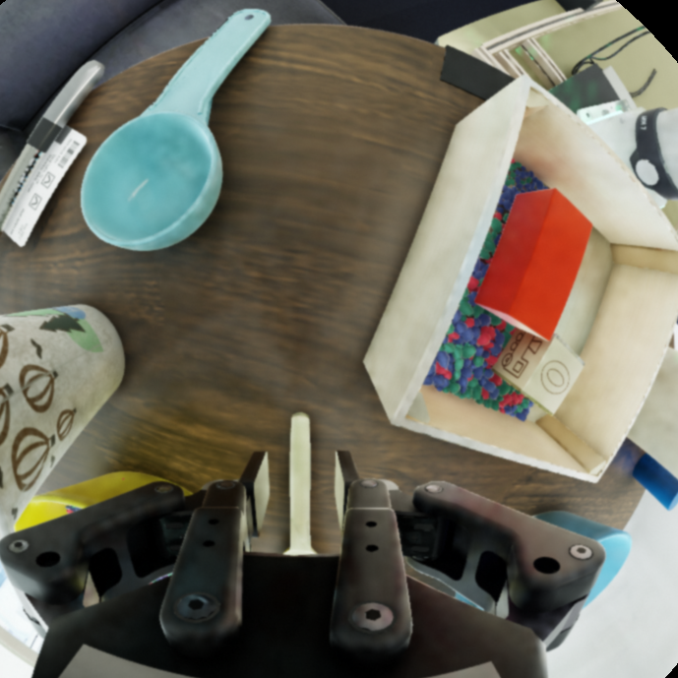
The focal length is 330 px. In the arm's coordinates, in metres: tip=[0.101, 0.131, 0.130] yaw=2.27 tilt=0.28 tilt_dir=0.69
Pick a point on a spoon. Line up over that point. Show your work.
Spoon: pixel (302, 421)
Going straight down, the gripper lands at: (303, 435)
Gap right in the image ≈ 0.000 m
Gap up in the image ≈ 0.008 m
Image right, in the arm's axes = (cos(yaw), sin(yaw)) = (cos(2.27), sin(2.27)) = (-0.644, 0.765)
Image up, in the arm's axes = (-sin(yaw), cos(yaw)) = (-0.765, -0.644)
Move = gap right * image right + gap up * image up = 0.000 * (-0.644, 0.765) + 0.008 * (-0.765, -0.644) = (-0.006, -0.005) m
New position = tip + move = (0.101, 0.131) + (-0.006, -0.005) = (0.095, 0.126) m
Distance to move = sqrt((-0.006)^2 + (-0.005)^2) = 0.008 m
Already lined up (within 0.02 m)? 0.008 < 0.02, so yes
